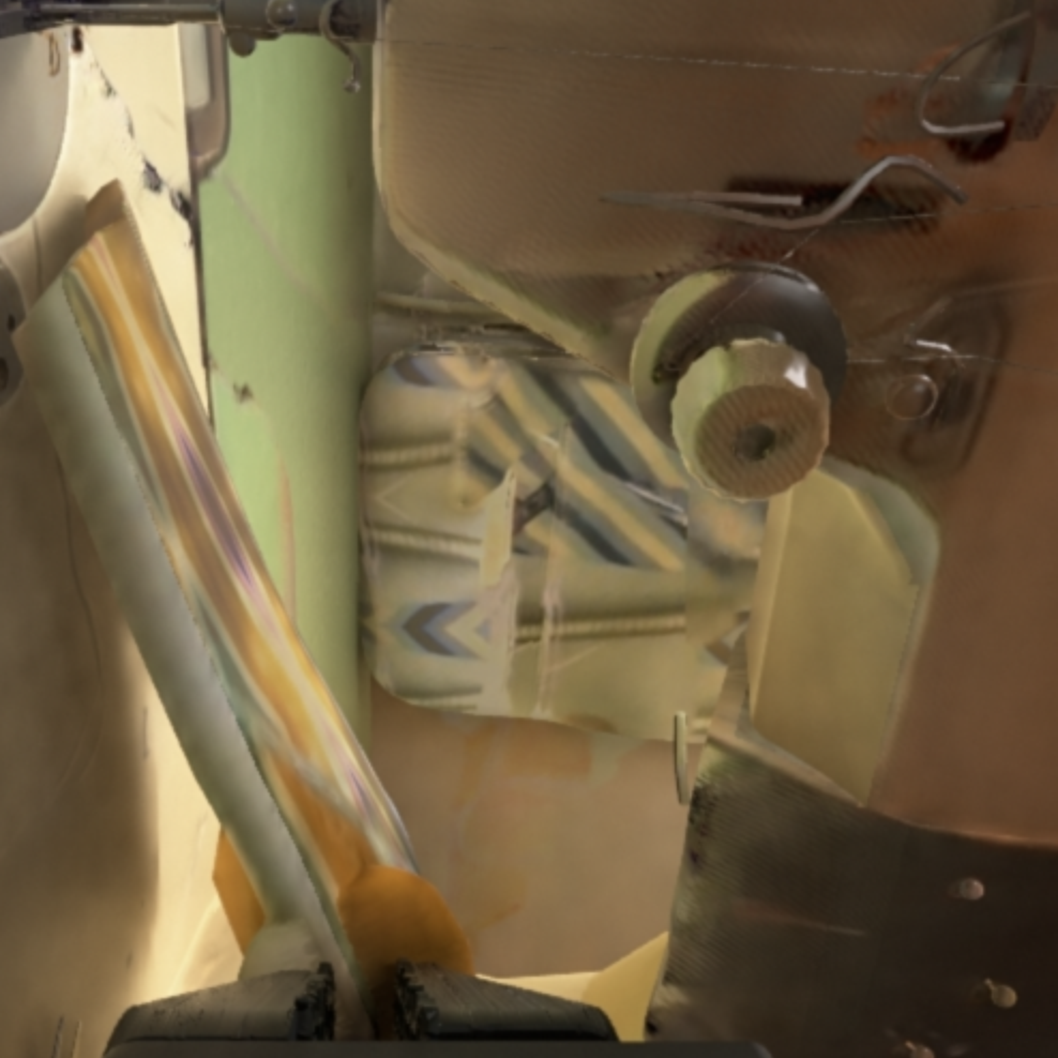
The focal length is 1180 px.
[request] Do you know how wide the sewing machine tension knob is in cm?
[reply] roughly 1.8cm
[request] What's the depth to the long narrow strip at column 144, row 500 in cm?
[reply] roughly 15.2cm
